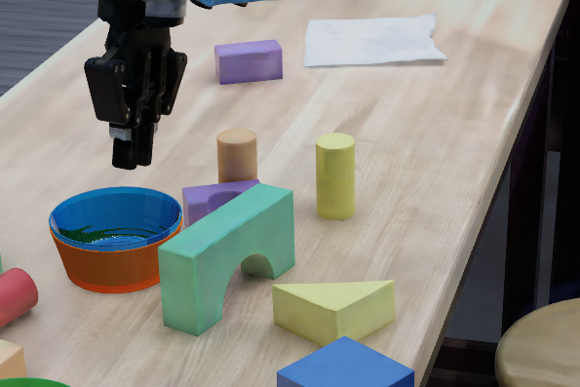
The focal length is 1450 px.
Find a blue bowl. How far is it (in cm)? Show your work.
Location: (153, 221)
Endpoints: (49, 224), (182, 212)
Size in the image = sqrt((182 - 49)**2 + (224 - 212)**2) = 134 px
Physical size ~ 11.9 cm
Distance from the camera = focal length * physical size / size in the image = 1450 * 11.9 / 134 = 128.8 cm
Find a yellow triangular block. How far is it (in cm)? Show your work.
Location: (301, 310)
Endpoints: (273, 316), (395, 311)
Size in the image = sqrt((395 - 273)**2 + (316 - 311)**2) = 122 px
Physical size ~ 10.4 cm
Distance from the camera = focal length * physical size / size in the image = 1450 * 10.4 / 122 = 123.6 cm
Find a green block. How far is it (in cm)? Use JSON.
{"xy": [243, 232], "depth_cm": 124.3}
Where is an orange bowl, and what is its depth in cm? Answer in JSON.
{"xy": [125, 278], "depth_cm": 127.6}
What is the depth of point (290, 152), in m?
1.557
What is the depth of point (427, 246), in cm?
135.9
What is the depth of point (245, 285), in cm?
130.1
